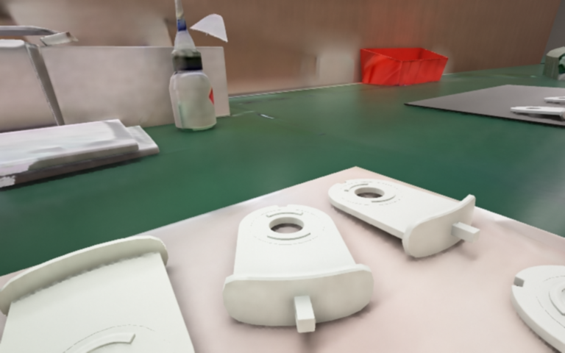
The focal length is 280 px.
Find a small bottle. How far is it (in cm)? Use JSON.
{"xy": [192, 105], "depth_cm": 38.3}
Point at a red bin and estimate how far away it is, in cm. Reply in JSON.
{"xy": [391, 72], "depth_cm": 85.4}
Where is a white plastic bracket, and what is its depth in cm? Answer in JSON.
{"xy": [549, 110], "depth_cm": 40.2}
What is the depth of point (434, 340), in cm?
10.0
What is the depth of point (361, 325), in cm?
10.7
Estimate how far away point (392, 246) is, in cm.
14.9
